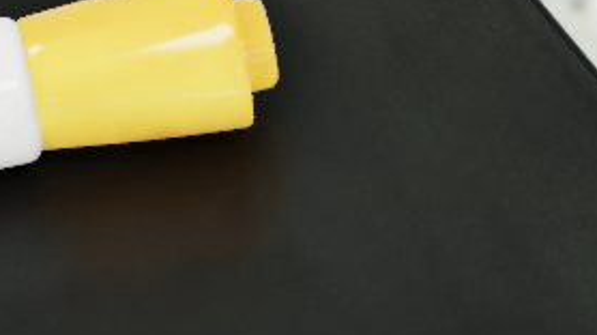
Q1. Along the viewing direction, how far away is the point at (462,333) (centimeters)?
A1. 45.4 centimetres

Q2. Let me know the depth of the point at (82,237). In centimeters, please.
A2. 46.2 centimetres

Q3. In this photo, does the point at (256,84) lie less than 20 centimetres from the point the shot was taken from?
A3. No

Q4. Measure how far the point at (419,41) and the point at (82,237) are from each other. In centimeters, please.
A4. 4.5 centimetres

Q5. Work out how far the point at (368,140) is from the camera's viewpoint. In centimeters, please.
A5. 46.8 centimetres

